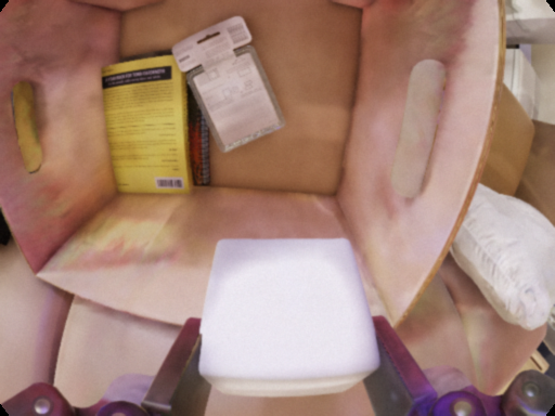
- the blister pack at [218, 90] left-right relation to gripper: Left
- the yellow paperback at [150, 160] distance (gripper tips): 33.5 centimetres
- Up/down (gripper camera) from the gripper's centerline to the blister pack at [218, 90]: Up
- the blister pack at [218, 90] depth along approach from the gripper tips: 22.0 centimetres
